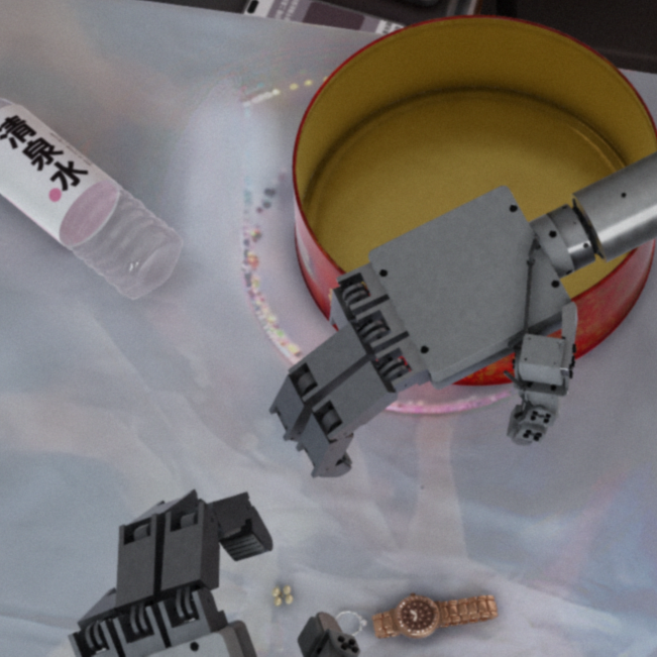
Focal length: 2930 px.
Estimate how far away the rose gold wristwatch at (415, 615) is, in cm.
203.2
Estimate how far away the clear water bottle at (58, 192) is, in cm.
218.0
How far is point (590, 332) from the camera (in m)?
2.143
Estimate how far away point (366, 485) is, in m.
2.097
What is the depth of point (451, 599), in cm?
205.2
